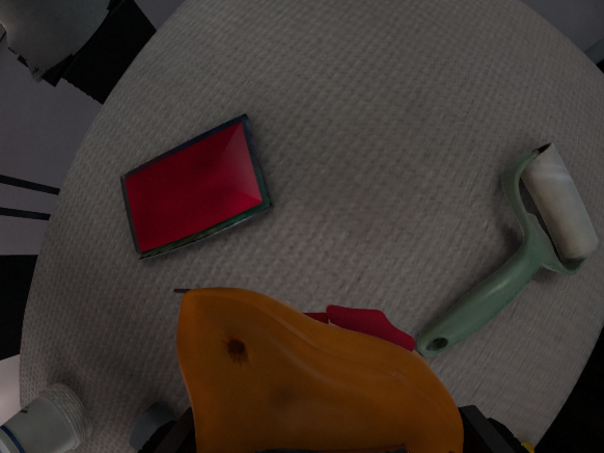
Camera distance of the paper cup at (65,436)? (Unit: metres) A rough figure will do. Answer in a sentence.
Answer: The camera sees the paper cup at (65,436) at a depth of 0.16 meters.
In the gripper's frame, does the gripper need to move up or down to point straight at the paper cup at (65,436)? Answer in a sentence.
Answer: In the gripper's frame, the vertical direction toward the paper cup at (65,436) is down.
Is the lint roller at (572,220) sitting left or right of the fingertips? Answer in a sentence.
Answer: Compared with the jaws, the lint roller at (572,220) is off to the right.
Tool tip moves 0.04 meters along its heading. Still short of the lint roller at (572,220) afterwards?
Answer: yes
